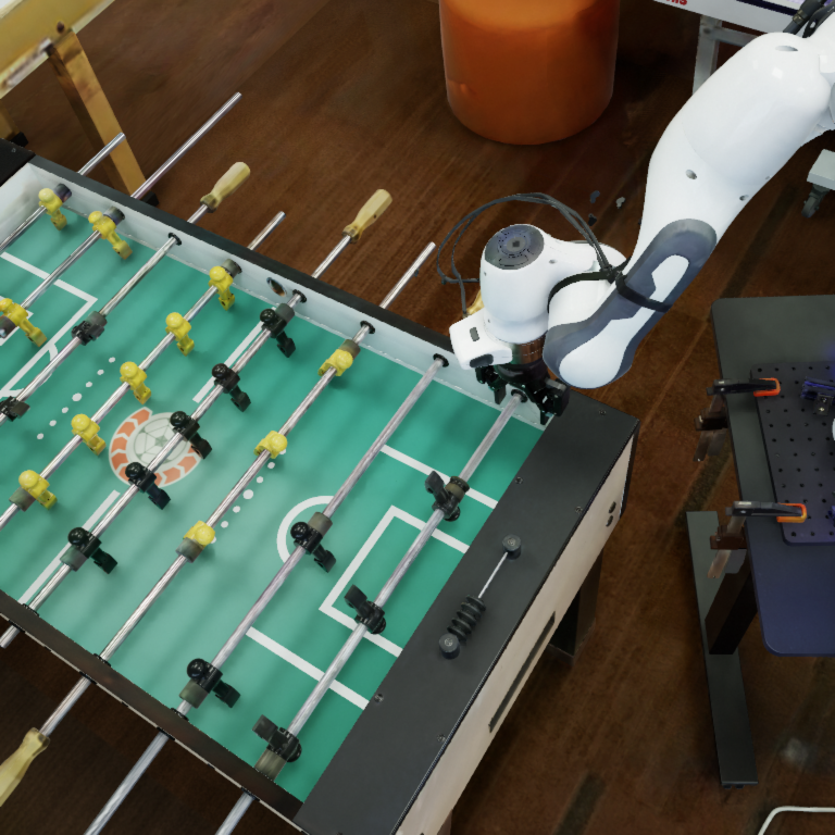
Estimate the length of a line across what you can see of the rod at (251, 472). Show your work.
True span: about 67.0 cm
Edges: (102, 657), (368, 327)
Span in pixels = sqrt((368 - 102)^2 + (657 - 327)^2) = 424 px
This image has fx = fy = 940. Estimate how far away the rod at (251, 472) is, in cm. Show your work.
Distance from the camera = focal length * true span / span in pixels = 940 * 67.0 / 424 = 148.5 cm
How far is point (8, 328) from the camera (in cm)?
169.4
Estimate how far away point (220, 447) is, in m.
1.603
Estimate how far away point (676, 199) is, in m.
0.911
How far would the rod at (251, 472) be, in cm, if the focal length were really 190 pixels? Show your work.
Distance from the camera = focal length * true span / span in pixels = 190 * 67.0 / 424 = 30.0 cm
